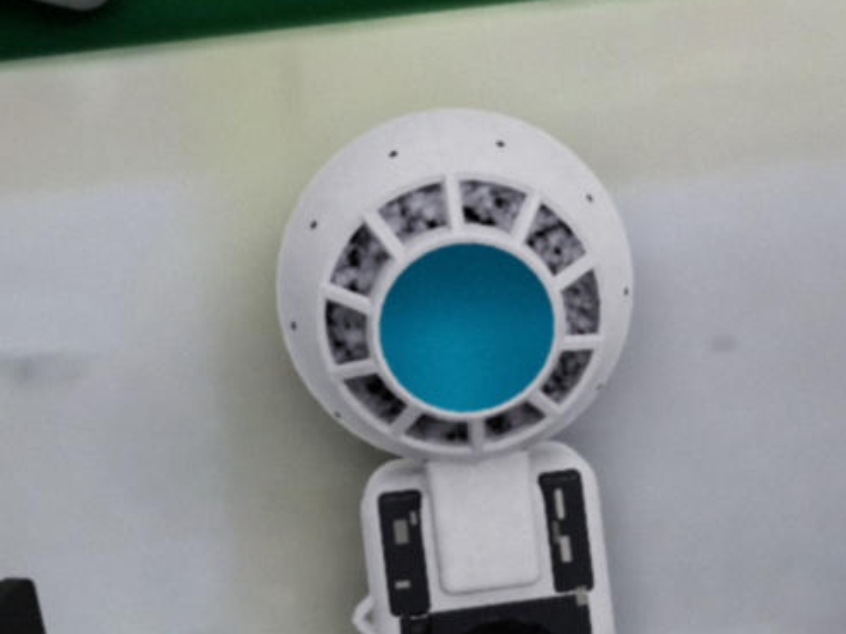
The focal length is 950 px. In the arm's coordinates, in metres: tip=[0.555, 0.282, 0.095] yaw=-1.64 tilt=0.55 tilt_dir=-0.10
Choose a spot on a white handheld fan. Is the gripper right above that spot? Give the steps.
White handheld fan: pixel (492, 597)
Spot straight below the gripper: (444, 541)
Gap right in the image ≈ 0.009 m
Gap up in the image ≈ -0.009 m
Image right, in the arm's axes = (cos(yaw), sin(yaw)) = (cos(-1.64), sin(-1.64)) = (-0.069, -0.998)
Image up, in the arm's axes = (-sin(yaw), cos(yaw)) = (0.998, -0.069)
Move = gap right · image right + gap up · image up = 0.009 · (-0.069, -0.998) + (-0.009) · (0.998, -0.069) = (-0.010, -0.008) m
Target = tip + move = (0.555, 0.282) + (-0.010, -0.008) = (0.545, 0.274) m
Distance to move = √((-0.010)² + (-0.008)²) = 0.013 m
Lined up (within 0.02 m)? 0.013 < 0.02, so yes
